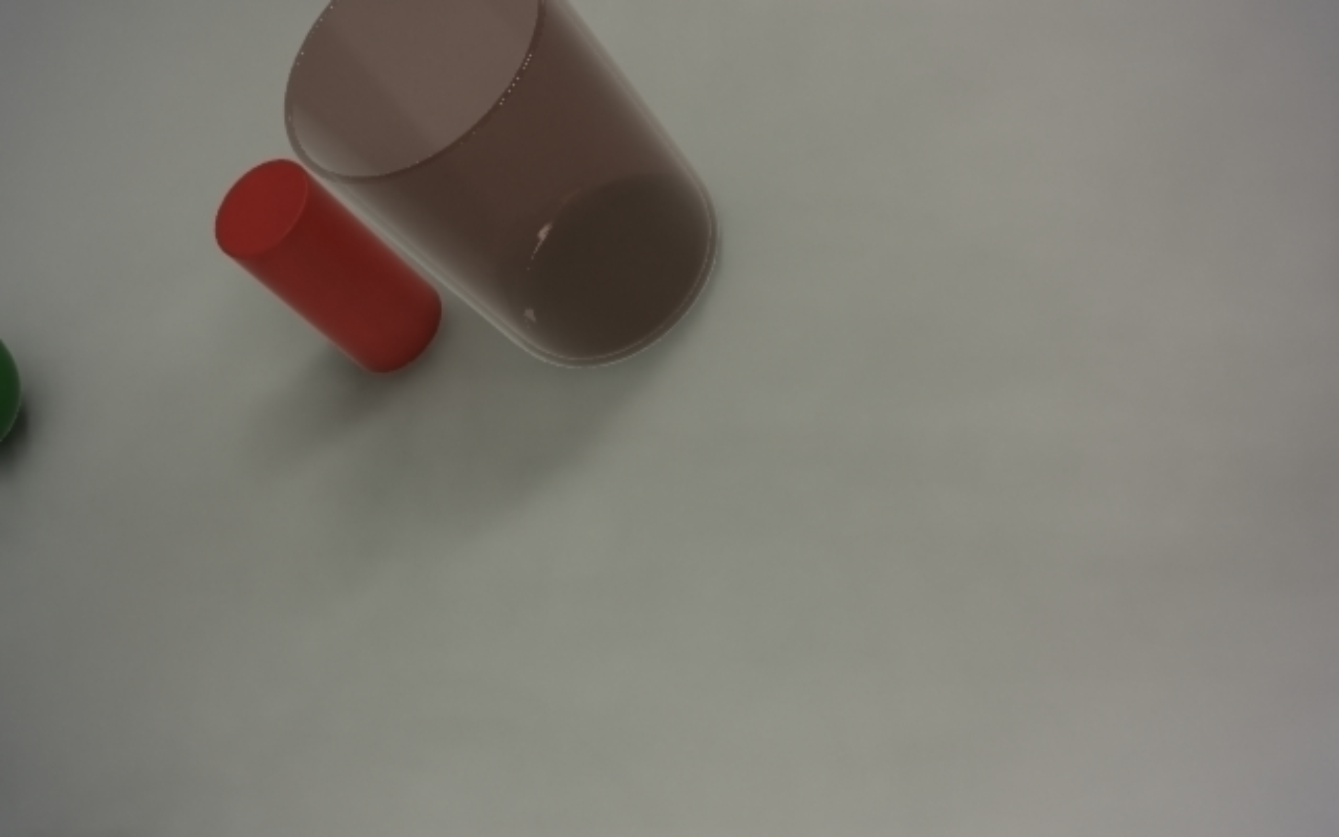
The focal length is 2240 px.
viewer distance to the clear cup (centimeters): 49.3
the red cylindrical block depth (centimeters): 52.7
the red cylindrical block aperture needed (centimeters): 2.7
